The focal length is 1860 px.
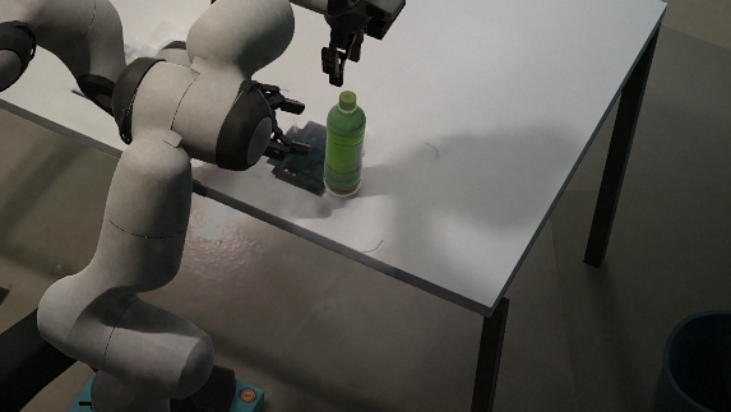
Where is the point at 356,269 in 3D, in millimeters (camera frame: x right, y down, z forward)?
(-19, 139, 4042)

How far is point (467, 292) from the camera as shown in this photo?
3058 millimetres

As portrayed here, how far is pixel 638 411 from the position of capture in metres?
3.84

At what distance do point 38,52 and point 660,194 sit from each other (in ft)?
5.08

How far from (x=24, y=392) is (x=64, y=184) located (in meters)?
1.01

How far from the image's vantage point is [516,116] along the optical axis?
3321 mm

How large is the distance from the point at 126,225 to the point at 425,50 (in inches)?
45.29

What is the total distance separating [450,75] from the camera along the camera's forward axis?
3.38 m

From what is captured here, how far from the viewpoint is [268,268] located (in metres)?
4.03

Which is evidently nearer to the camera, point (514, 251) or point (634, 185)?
point (514, 251)

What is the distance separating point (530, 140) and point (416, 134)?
0.20 meters

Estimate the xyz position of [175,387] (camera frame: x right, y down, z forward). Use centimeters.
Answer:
(-25.3, 24.1, 247.4)

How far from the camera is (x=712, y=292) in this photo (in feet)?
13.28

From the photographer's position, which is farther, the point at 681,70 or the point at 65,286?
the point at 681,70

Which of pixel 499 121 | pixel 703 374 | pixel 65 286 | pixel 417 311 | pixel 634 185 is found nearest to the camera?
pixel 65 286

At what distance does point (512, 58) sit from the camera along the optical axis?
3.42 metres

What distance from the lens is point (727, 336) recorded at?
364.0 cm

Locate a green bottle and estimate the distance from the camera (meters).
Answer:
(350, 146), 3.074 meters
